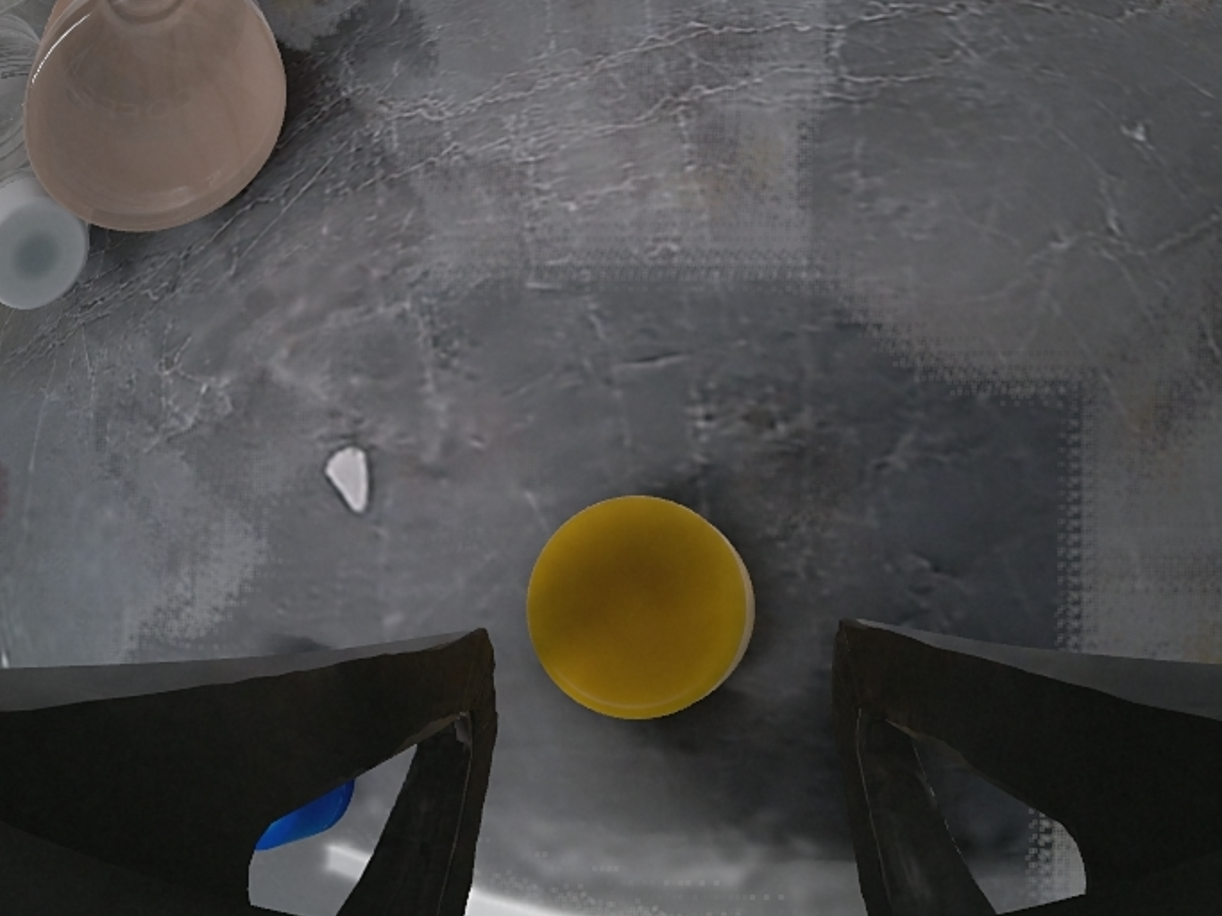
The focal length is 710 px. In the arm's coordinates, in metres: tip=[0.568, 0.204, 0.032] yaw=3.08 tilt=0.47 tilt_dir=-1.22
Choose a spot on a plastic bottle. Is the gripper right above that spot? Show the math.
Plastic bottle: pixel (149, 72)
Where the gripper would land: (666, 681)
Offset right in the picture ~ -0.096 m
Offset up in the picture ~ 0.109 m
Picture right, in the arm's axes = (cos(yaw), sin(yaw)) = (cos(3.08), sin(3.08)) = (-0.998, 0.062)
Picture up, in the arm's axes = (-sin(yaw), cos(yaw)) = (-0.062, -0.998)
Move = offset right * picture right + offset up * picture up = -0.096 * (-0.998, 0.062) + 0.109 * (-0.062, -0.998) = (0.089, -0.115) m
Goal = tip + move = (0.568, 0.204) + (0.089, -0.115) = (0.657, 0.089) m
Length of the move = sqrt(0.089**2 + (-0.115)**2) = 0.145 m
Lined up (within 0.02 m)? 0.145 >= 0.02, so no
